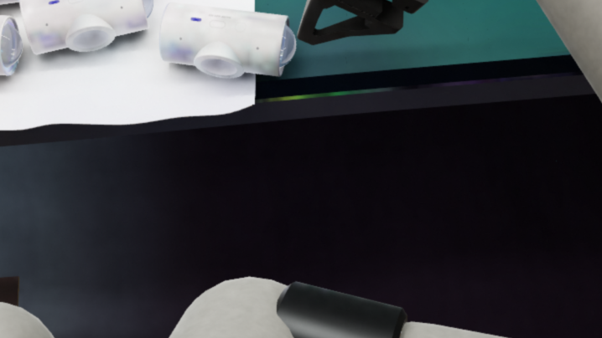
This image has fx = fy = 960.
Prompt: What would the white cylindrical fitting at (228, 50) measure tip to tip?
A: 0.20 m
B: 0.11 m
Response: B

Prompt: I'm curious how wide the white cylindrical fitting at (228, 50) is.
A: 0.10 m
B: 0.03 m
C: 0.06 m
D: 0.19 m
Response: C

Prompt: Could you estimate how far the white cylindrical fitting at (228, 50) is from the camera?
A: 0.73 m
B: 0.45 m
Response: A

